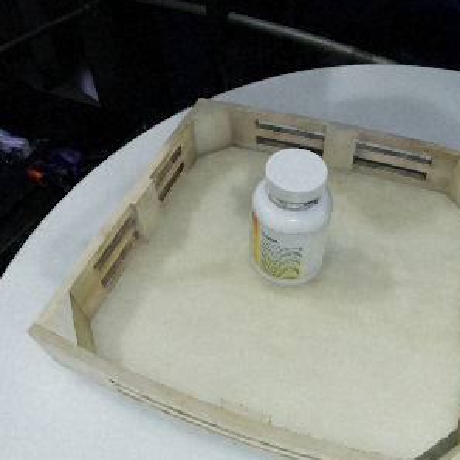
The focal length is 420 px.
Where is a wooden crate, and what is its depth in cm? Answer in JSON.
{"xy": [405, 343], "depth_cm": 26.4}
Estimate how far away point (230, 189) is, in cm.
39.6
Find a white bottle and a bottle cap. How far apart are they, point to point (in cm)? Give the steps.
White bottle: pixel (298, 240), depth ≈ 26.9 cm
Bottle cap: pixel (285, 180), depth ≈ 25.5 cm
Gap in the image plane ≈ 4.1 cm
Depth gap = 26.9 - 25.5 = 1.4 cm
Distance = sqrt(gap in the image plane^2 + depth gap^2) = sqrt(4.1^2 + 1.4^2) = 4.3 cm
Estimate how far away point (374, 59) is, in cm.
88.5
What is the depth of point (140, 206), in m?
0.331
